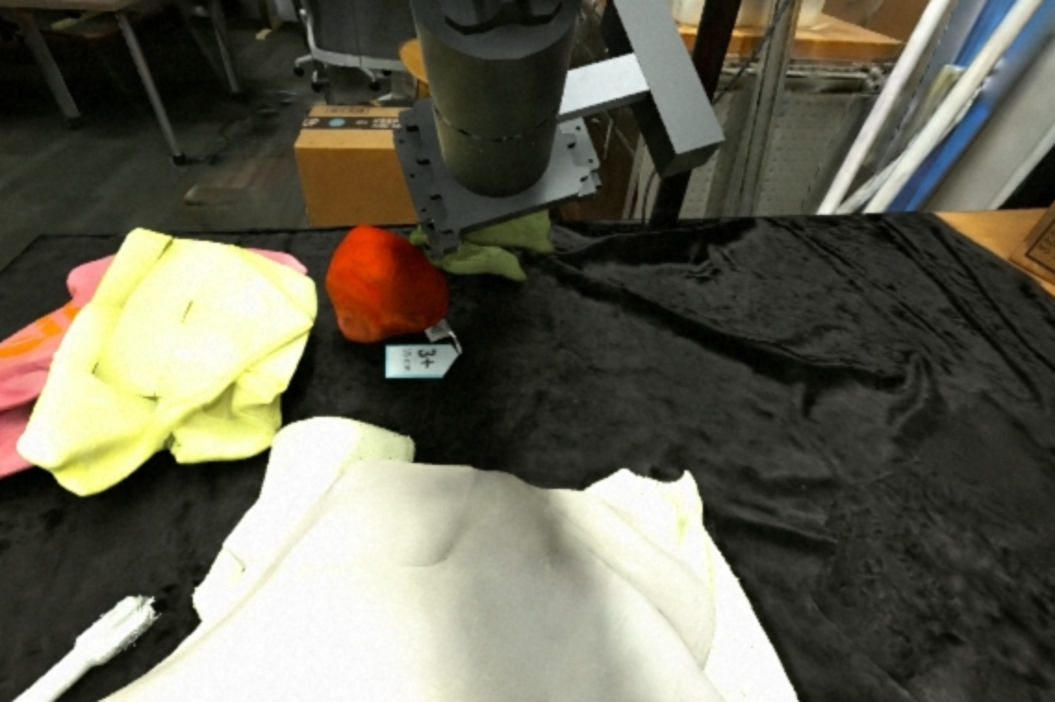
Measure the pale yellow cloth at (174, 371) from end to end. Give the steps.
Physical size ≈ 14.4 cm
Opposite edges: (134, 470), (228, 244)
Size in the image = sqrt((228 - 134)^2 + (470 - 244)^2) = 245 px
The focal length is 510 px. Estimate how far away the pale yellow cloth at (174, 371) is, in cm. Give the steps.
Distance = focal length * physical size / size in the image = 510 * 14.4 / 245 = 30.0 cm
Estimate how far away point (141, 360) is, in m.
0.28
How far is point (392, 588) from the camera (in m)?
0.16
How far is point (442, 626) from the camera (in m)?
0.15
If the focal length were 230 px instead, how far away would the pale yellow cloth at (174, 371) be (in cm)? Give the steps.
Distance = focal length * physical size / size in the image = 230 * 14.4 / 245 = 13.5 cm
